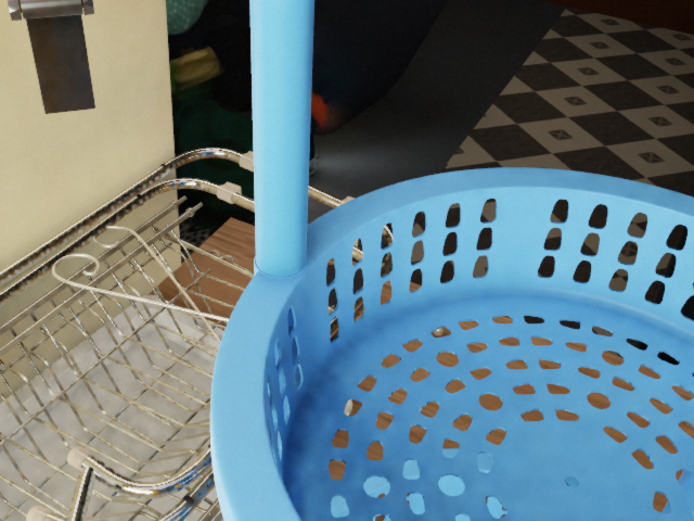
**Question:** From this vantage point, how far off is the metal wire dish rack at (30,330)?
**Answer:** Roughly 614 millimetres

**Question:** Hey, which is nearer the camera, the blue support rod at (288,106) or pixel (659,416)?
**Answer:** The blue support rod at (288,106)

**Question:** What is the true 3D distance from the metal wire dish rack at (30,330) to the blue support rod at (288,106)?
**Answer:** Roughly 410 millimetres

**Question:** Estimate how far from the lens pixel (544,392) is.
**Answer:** Roughly 376 millimetres

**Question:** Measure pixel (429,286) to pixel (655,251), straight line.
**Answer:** Roughly 113 millimetres

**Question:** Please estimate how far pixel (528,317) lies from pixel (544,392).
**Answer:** Roughly 1539 millimetres

